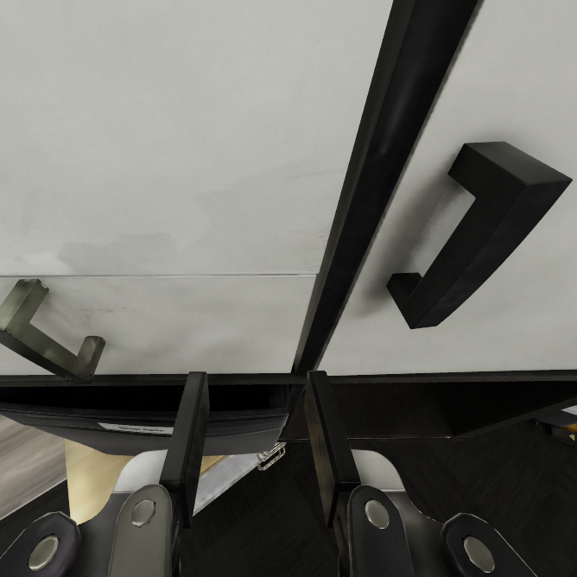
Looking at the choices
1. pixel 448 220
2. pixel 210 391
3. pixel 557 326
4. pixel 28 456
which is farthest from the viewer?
pixel 28 456

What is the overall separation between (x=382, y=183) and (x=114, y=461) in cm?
70.3

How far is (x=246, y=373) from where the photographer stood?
0.945 feet

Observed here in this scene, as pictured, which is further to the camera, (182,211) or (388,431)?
(388,431)

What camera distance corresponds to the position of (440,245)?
14.2cm

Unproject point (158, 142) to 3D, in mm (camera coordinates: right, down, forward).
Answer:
(-47, -54, 81)

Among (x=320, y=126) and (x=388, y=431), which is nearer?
(x=320, y=126)

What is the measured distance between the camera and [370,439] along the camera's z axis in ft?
2.032

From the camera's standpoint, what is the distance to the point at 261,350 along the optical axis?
242 mm

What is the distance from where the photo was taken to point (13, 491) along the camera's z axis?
115.1cm

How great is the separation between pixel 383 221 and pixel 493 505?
1732 millimetres

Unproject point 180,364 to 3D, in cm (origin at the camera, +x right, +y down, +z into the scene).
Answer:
(-10.8, 6.5, 25.8)

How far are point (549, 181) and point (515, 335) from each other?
0.203 metres

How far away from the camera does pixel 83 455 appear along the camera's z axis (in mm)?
552

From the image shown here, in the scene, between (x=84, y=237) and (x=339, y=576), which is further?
(x=84, y=237)

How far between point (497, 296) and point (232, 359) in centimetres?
20.4

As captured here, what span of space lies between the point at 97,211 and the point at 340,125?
0.350 feet

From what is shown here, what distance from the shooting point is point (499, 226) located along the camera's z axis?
3.68 inches

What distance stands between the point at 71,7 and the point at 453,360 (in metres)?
0.339

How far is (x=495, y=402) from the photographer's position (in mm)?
525

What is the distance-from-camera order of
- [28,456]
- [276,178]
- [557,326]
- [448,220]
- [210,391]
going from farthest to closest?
[28,456]
[210,391]
[557,326]
[448,220]
[276,178]

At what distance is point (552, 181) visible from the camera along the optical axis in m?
0.083

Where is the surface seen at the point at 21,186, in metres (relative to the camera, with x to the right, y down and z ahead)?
(-0.110, -0.043, 0.088)
